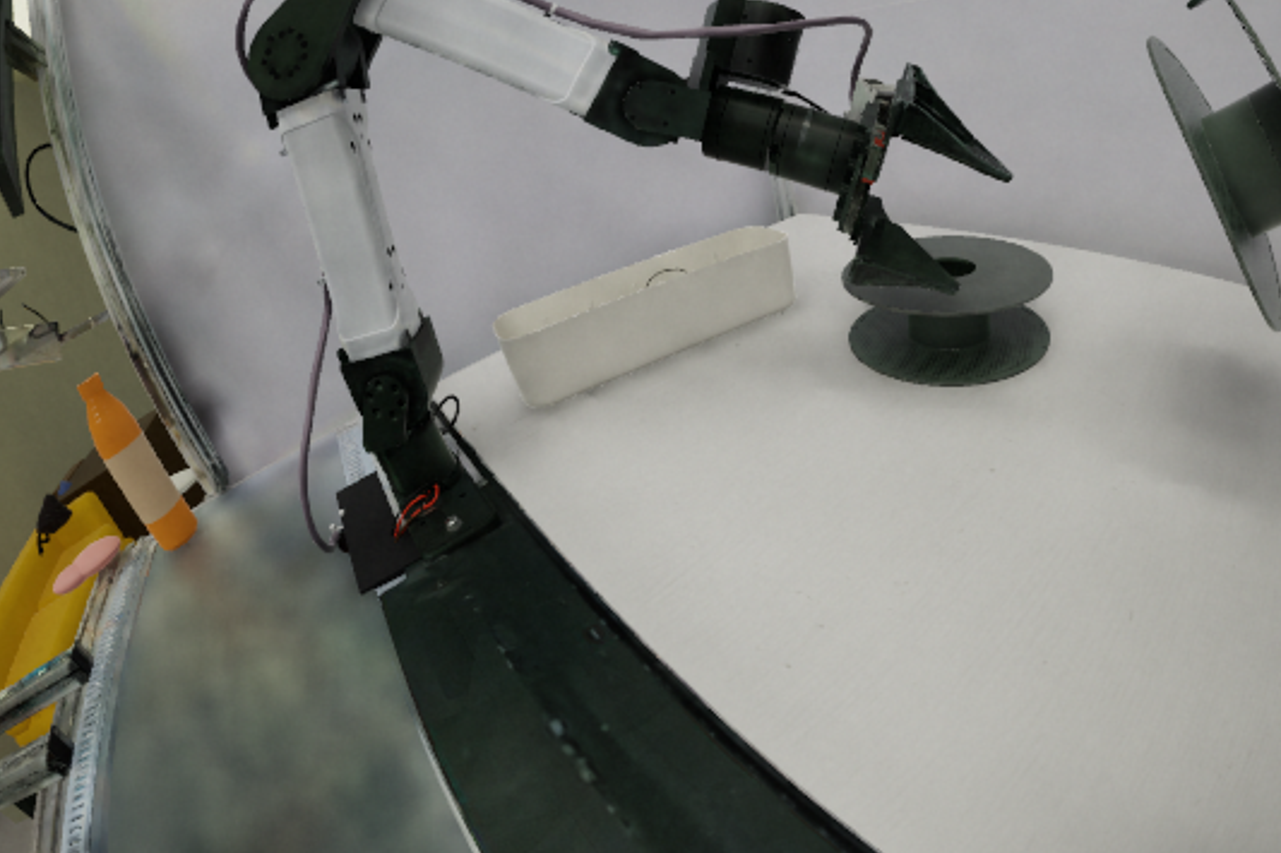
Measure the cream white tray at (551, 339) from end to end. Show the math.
Physical span ≈ 32.0 cm
Edges: (509, 366), (790, 254)
Span in the image = sqrt((790 - 509)^2 + (366 - 254)^2) = 302 px
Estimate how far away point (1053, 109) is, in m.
0.589
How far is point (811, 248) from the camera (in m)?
0.823
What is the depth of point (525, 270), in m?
0.820
